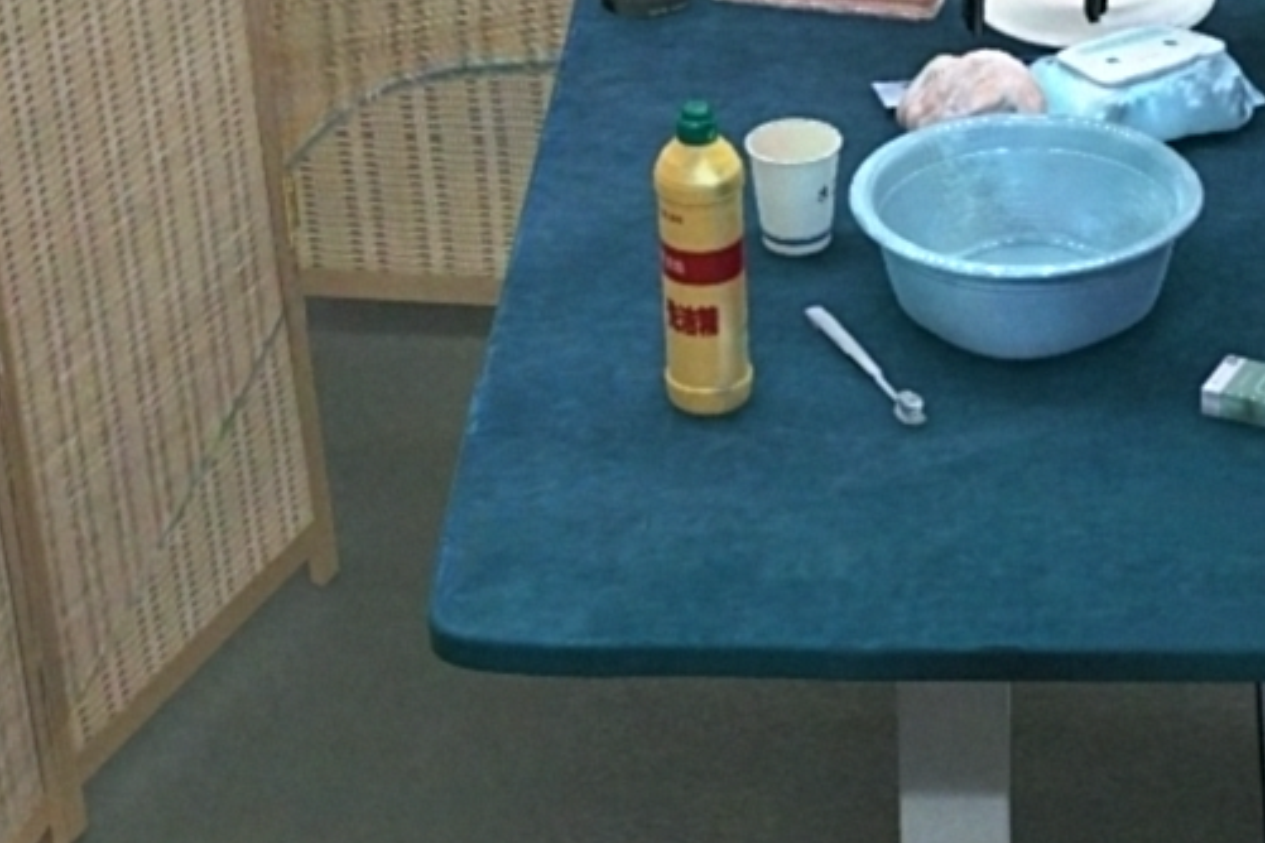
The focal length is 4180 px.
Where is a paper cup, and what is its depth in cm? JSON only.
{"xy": [809, 162], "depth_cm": 319.4}
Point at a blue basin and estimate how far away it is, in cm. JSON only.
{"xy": [1016, 238], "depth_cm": 324.8}
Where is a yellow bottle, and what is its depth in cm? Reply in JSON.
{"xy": [693, 195], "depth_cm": 294.6}
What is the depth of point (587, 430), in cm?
303.7
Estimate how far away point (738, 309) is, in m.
3.01
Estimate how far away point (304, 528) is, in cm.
422.8
